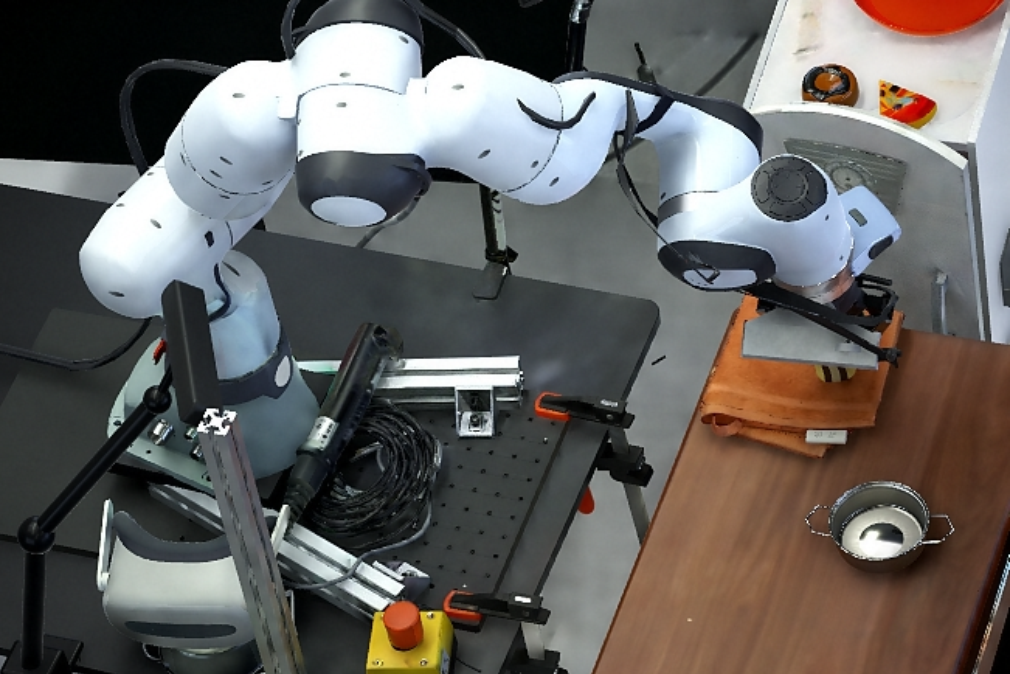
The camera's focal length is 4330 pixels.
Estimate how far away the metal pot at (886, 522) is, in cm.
437.4
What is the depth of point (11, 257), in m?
4.788
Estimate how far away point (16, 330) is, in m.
4.715
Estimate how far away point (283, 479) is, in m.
4.429
